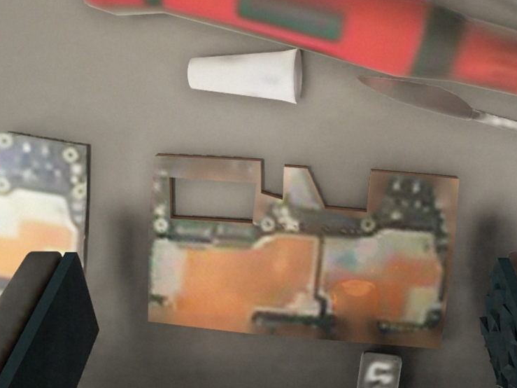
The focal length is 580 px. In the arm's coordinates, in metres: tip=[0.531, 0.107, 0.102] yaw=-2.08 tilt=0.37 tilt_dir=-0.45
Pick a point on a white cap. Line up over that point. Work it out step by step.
White cap: at (271, 78)
Going straight down, the gripper lands at: (292, 247)
Offset right in the picture: about -0.004 m
Offset up in the picture: about 0.038 m
Picture right, in the arm's axes = (cos(yaw), sin(yaw)) = (cos(-2.08), sin(-2.08)) = (-0.487, -0.873)
Picture up, in the arm's axes = (-sin(yaw), cos(yaw)) = (0.873, -0.487)
Move = offset right * picture right + offset up * picture up = -0.004 * (-0.487, -0.873) + 0.038 * (0.873, -0.487) = (0.035, -0.015) m
Target = tip + move = (0.531, 0.107) + (0.035, -0.015) = (0.566, 0.092) m
Distance to move = sqrt(0.035^2 + (-0.015)^2) = 0.038 m
Lined up to begin with (within 0.02 m)? 0.038 >= 0.02, so no
